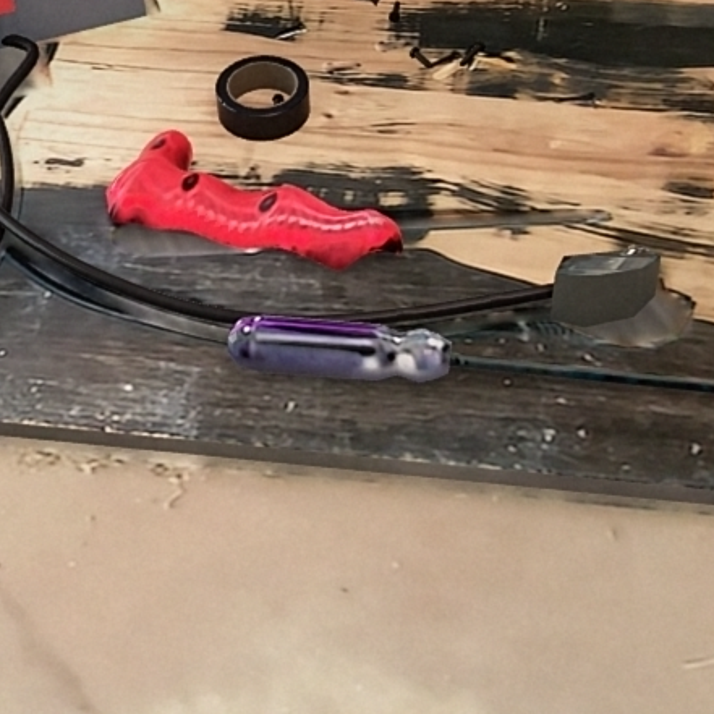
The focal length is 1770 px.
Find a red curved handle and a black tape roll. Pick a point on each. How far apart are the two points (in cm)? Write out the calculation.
Red curved handle: at (196, 204), depth: about 85.6 cm
Black tape roll: at (233, 88), depth: about 91.4 cm
Gap in the image plane: about 7.4 cm
Depth gap = 91.4 - 85.6 = 5.8 cm
Straight-line distance = sqrt(gap in the image plane^2 + depth gap^2) = sqrt(7.4^2 + 5.8^2) = 9.4 cm
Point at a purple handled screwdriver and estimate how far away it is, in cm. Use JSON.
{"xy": [369, 353], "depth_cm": 78.6}
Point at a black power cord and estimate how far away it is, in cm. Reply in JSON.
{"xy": [625, 295], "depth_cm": 80.9}
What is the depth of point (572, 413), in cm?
79.0
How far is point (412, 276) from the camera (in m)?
0.84
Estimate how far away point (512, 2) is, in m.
0.96
